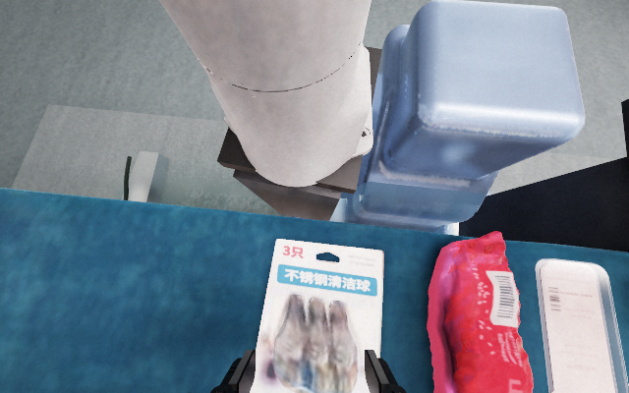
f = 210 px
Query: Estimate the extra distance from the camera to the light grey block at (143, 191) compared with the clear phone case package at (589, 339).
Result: It's 74.9 centimeters deeper.
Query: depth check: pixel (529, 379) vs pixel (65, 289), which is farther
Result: I'd go with pixel (65, 289).
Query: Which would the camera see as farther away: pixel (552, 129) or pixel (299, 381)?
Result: That's pixel (552, 129).
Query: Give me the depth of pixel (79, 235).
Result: 25.3 centimeters, roughly.
